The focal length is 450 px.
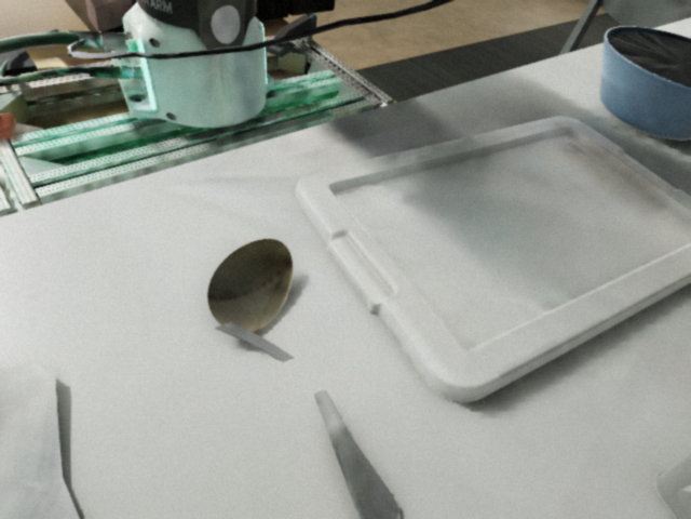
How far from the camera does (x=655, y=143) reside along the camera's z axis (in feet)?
1.622

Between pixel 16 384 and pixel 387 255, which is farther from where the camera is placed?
pixel 387 255

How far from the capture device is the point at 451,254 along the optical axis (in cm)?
32.1

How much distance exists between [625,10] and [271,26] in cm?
85.4

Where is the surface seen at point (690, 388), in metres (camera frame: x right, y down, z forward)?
(0.212, 0.079, 0.279)

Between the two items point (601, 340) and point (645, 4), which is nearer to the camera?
point (601, 340)

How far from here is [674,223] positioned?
389 millimetres

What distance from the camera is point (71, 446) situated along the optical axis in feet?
0.681

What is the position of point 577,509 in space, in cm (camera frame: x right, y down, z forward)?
(11.3, 12.2, 22.0)

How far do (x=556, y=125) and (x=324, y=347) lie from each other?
0.354 m

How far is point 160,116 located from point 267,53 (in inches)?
10.82

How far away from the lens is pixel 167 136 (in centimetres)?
56.4

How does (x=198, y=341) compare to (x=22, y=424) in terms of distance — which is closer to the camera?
(x=22, y=424)

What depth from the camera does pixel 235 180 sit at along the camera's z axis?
352mm

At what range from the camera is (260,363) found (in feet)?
0.817

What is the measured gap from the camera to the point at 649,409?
265mm

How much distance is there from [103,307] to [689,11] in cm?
128.8
